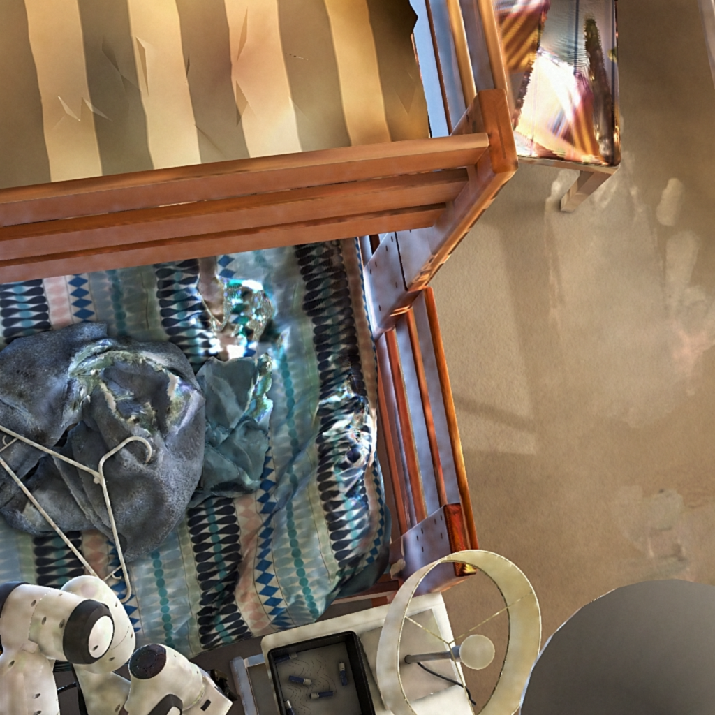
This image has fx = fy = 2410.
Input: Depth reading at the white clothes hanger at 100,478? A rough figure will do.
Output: Approximately 15 ft.
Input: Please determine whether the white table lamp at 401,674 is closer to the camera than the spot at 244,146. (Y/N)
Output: N.
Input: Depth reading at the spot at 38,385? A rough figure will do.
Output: Approximately 15 ft.
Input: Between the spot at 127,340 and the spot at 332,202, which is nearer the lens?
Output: The spot at 332,202.
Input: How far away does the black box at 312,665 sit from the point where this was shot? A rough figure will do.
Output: Approximately 15 ft.
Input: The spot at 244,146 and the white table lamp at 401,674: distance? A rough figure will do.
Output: Approximately 4 ft.
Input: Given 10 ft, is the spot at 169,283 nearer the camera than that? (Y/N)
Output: N.
